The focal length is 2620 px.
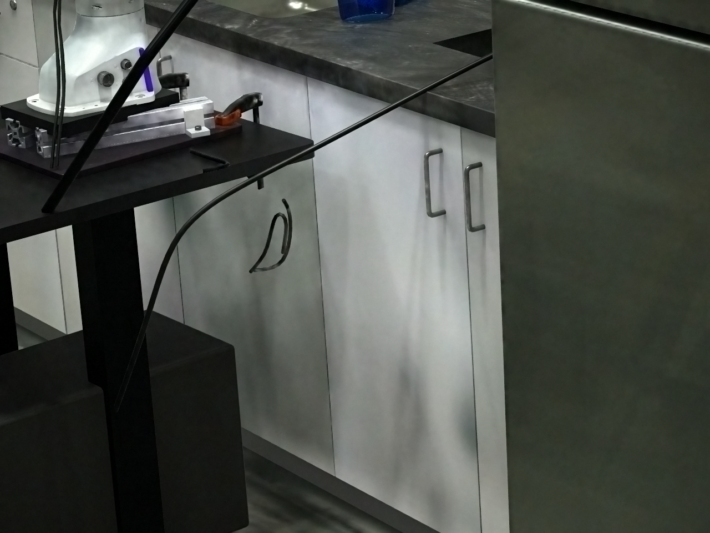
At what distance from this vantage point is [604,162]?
3247mm

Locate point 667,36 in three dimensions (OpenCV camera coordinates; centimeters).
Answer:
(36.9, -27.1, 310.0)

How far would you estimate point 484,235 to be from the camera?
401.4 cm

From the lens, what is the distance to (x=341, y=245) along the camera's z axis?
436.4 centimetres

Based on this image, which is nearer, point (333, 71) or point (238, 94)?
point (333, 71)

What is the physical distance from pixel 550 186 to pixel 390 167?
0.86m

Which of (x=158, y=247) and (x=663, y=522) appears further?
(x=158, y=247)

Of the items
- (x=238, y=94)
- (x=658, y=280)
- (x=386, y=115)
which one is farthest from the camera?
(x=238, y=94)

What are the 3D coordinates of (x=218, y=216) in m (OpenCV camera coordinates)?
(-0.244, -0.090, 4.683)

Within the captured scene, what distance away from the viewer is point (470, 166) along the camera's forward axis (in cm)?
396.2

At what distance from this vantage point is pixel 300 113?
14.330 ft

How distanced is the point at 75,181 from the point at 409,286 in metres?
0.56

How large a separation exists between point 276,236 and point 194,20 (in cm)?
40.2

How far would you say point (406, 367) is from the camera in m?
4.29

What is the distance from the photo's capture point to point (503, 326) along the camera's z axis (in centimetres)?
350.8

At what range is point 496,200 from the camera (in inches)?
156.12

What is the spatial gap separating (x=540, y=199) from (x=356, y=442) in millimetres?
1194

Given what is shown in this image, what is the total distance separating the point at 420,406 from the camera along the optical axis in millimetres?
4282

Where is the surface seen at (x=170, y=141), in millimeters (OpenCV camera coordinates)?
(-298, -201, 4233)

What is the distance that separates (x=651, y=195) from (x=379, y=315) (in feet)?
3.89

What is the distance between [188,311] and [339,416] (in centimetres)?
48.8

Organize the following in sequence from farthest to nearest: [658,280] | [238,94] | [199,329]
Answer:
[199,329], [238,94], [658,280]
